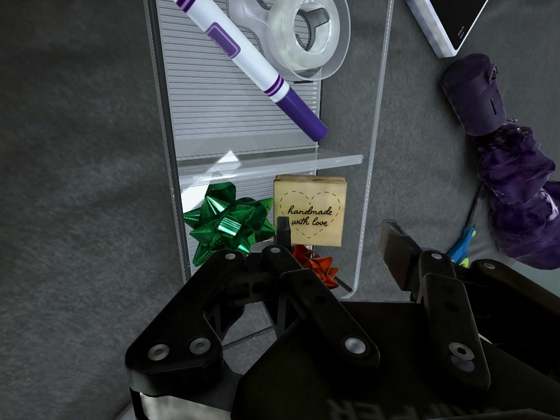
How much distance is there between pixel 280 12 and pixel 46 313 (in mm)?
229

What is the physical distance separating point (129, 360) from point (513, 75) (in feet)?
1.51

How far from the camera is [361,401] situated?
6.3cm

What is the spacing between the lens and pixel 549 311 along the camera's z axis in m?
0.09

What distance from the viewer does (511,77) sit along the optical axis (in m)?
0.34

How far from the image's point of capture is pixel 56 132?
5.87 inches

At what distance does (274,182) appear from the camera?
7.94 inches

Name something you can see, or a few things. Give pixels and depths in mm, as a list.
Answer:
- dark purple crinkled fabric [474, 101]: 265 mm

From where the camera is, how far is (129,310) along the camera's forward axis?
200 millimetres

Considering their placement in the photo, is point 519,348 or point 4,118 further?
point 4,118

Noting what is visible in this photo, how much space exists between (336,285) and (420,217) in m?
0.19

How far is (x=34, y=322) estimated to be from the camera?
0.574 ft

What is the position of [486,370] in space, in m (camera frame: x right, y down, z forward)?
(0.047, 0.037, 0.065)

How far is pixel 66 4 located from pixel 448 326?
20.3cm

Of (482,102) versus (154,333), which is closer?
(154,333)

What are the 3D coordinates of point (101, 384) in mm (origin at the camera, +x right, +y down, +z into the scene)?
(-130, 127, 208)

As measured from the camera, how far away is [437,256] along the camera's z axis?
118 mm

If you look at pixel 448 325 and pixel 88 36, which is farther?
pixel 88 36
